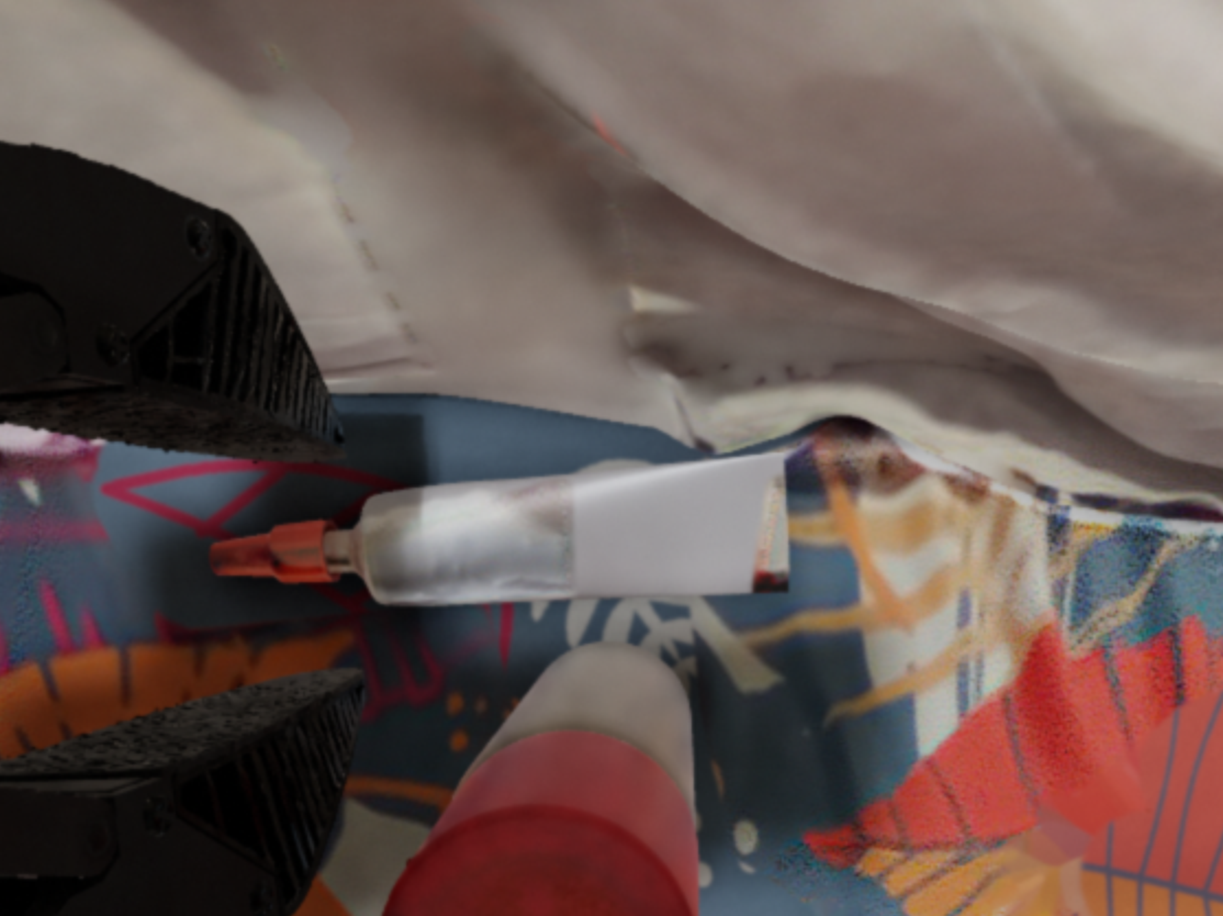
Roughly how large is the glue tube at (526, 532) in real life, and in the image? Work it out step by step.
Real span ≈ 10.1 cm
Opposite edges: (322, 540), (787, 522)
Apparent span = sqrt((787 - 322)^2 + (540 - 522)^2) = 465 px
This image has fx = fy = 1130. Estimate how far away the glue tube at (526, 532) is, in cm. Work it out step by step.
Distance from the camera = focal length * real span / apparent span = 1130 * 10.1 / 465 = 24.5 cm
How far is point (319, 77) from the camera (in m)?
0.160
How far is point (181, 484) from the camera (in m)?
0.252
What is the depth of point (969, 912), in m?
0.270
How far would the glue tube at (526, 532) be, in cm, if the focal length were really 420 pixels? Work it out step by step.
Distance from the camera = focal length * real span / apparent span = 420 * 10.1 / 465 = 9.1 cm
